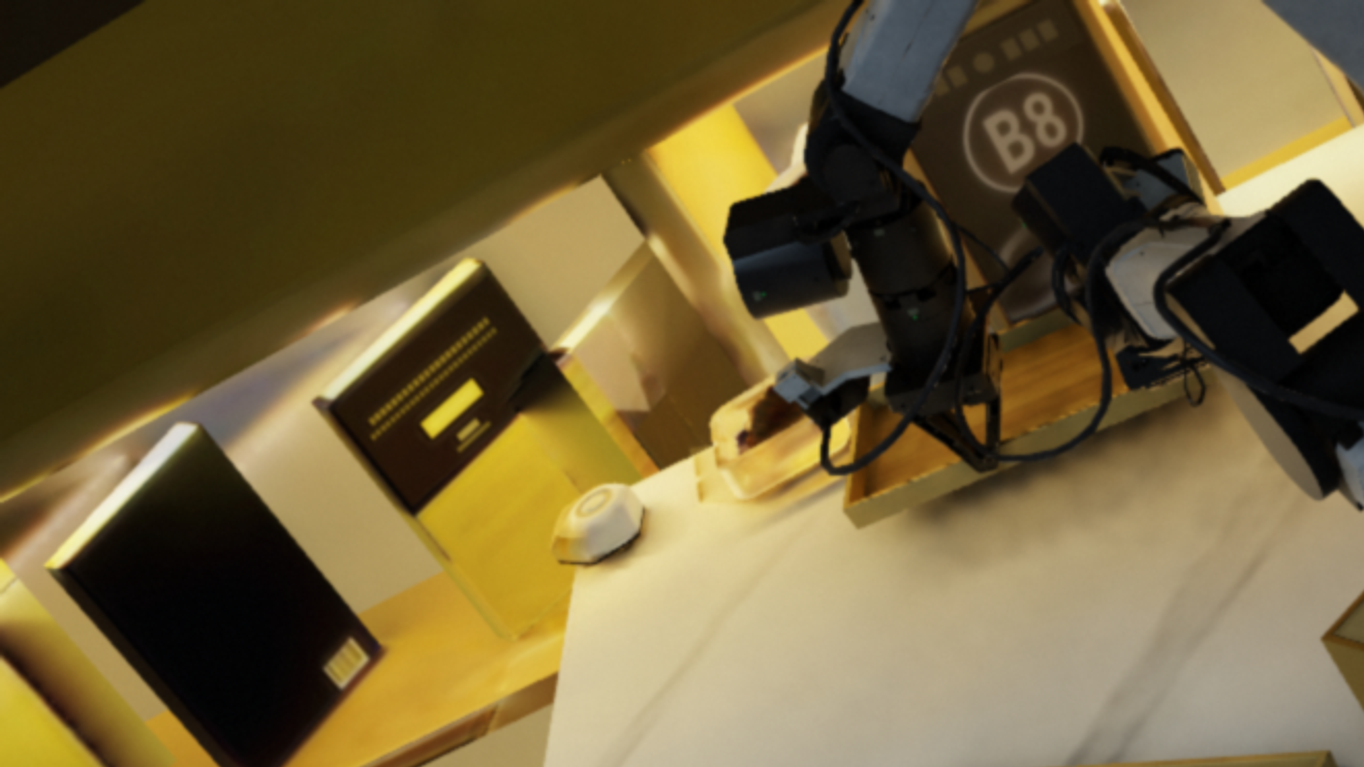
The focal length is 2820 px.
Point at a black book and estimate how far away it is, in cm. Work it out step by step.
Location: (187, 544)
Endpoints: (115, 488), (318, 719)
Apparent span = √((318 - 115)² + (719 - 488)²) = 308 px
Real span ≈ 26.6 cm
Distance from the camera = focal length × real span / apparent span = 2820 × 26.6 / 308 = 243.5 cm
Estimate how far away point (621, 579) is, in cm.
205.0
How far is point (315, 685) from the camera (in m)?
2.414
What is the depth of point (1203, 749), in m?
1.537
